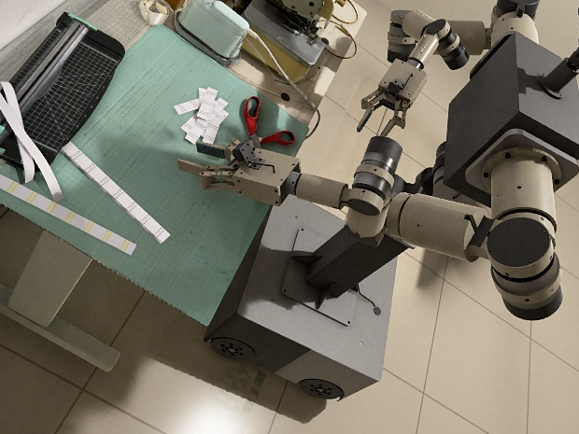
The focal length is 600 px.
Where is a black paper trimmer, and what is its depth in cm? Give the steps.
Pixel: (76, 86)
Endpoints: (27, 58), (93, 111)
Span in the image = √((93 - 27)² + (111 - 58)²) = 85 px
Physical span ≈ 15.8 cm
Depth = focal length · physical span / span in the image = 600 · 15.8 / 85 = 111.5 cm
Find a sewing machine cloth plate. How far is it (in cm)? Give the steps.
Pixel: (275, 25)
Endpoints: (248, 6), (318, 57)
Span in the image = √((318 - 248)² + (57 - 6)²) = 87 px
Physical span ≈ 21.8 cm
Depth = focal length · physical span / span in the image = 600 · 21.8 / 87 = 150.3 cm
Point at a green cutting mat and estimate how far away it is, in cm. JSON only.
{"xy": [131, 138], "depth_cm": 121.6}
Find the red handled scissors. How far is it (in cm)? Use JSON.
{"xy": [252, 124], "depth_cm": 140.7}
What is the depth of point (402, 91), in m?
1.32
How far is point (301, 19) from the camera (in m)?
1.58
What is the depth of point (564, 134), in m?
1.20
